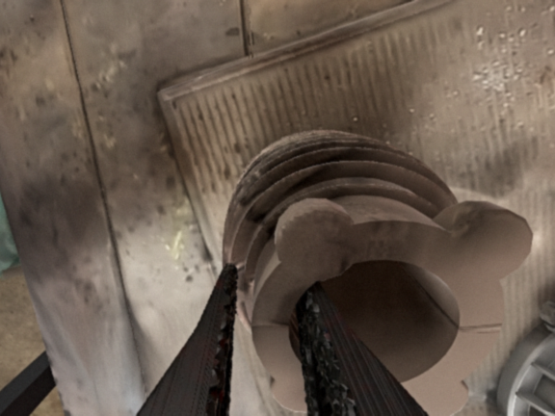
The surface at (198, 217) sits 0.20 m from the camera.
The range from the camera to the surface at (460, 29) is 0.20 m.
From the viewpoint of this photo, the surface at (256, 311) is 0.09 m away.
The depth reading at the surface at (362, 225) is 0.08 m.
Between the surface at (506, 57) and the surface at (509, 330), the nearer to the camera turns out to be the surface at (506, 57).
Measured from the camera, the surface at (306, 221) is 0.08 m away.
